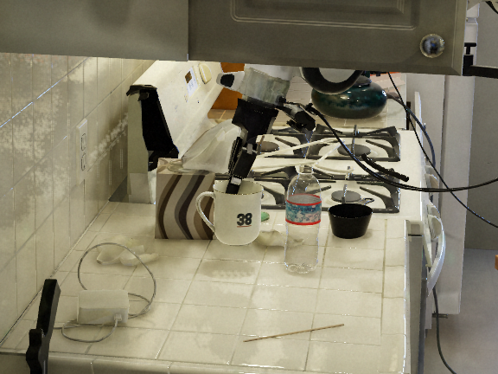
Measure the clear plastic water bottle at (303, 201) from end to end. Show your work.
True span ≈ 19.7 cm
Edge pixels: (301, 273), (305, 163)
Apparent span = √((305 - 301)² + (273 - 163)²) = 110 px
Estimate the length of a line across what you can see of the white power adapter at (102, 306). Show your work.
True span ≈ 8.2 cm
Edge pixels: (76, 306), (128, 306)
Apparent span = 128 - 76 = 52 px
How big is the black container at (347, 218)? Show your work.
True span ≈ 8.3 cm
Edge pixels: (330, 225), (371, 215)
Apparent span = √((371 - 330)² + (225 - 215)²) = 42 px
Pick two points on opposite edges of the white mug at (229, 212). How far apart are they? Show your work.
True span ≈ 10.9 cm
Edge pixels: (199, 212), (261, 212)
Apparent span = 261 - 199 = 62 px
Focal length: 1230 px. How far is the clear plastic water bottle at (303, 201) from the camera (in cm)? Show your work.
Depth = focal length · true span / apparent span = 1230 · 19.7 / 110 = 220.3 cm
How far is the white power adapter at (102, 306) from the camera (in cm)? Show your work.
Depth = focal length · true span / apparent span = 1230 · 8.2 / 52 = 194.0 cm
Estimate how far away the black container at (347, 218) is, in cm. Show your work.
Depth = focal length · true span / apparent span = 1230 · 8.3 / 42 = 243.1 cm
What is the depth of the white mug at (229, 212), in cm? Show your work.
Depth = focal length · true span / apparent span = 1230 · 10.9 / 62 = 216.2 cm
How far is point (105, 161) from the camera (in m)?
2.540
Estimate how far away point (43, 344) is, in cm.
174.5
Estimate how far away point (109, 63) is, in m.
2.518
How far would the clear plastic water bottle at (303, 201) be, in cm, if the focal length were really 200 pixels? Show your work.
Depth = focal length · true span / apparent span = 200 · 19.7 / 110 = 35.8 cm
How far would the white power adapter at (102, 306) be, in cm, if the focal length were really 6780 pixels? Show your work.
Depth = focal length · true span / apparent span = 6780 · 8.2 / 52 = 1069.2 cm
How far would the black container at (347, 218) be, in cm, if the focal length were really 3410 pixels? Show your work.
Depth = focal length · true span / apparent span = 3410 · 8.3 / 42 = 673.9 cm
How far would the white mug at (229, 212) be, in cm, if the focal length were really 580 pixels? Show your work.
Depth = focal length · true span / apparent span = 580 · 10.9 / 62 = 102.0 cm
